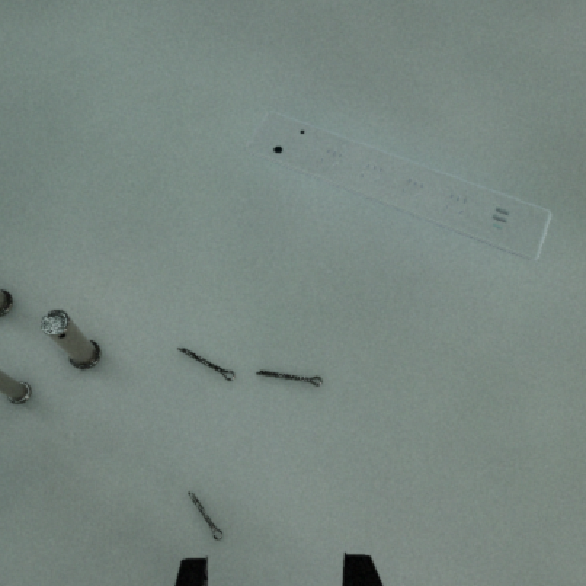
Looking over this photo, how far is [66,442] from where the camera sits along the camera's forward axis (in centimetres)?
32.5

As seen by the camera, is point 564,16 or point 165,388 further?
point 564,16

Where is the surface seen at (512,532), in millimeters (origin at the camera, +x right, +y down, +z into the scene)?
(153, 171, 325)

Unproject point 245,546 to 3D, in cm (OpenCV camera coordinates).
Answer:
(-3.4, 17.8, 30.3)

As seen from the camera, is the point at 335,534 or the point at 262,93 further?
the point at 262,93

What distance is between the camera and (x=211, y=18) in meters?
0.57

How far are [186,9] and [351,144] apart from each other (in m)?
0.28

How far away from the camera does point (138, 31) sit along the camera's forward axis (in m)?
0.55

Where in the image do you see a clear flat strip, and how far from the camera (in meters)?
[380,183], 0.465 meters

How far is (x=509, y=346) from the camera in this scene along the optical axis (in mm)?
396

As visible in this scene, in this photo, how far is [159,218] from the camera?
0.43m

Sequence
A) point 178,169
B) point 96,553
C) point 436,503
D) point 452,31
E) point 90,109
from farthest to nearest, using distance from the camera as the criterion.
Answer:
point 452,31 > point 90,109 > point 178,169 > point 436,503 > point 96,553

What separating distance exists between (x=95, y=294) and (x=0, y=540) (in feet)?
0.66

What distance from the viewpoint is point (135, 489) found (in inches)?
12.34

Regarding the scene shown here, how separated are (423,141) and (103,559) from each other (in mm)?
471

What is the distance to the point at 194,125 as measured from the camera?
0.49 m

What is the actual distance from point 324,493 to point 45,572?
202 mm

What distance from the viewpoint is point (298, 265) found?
418 millimetres
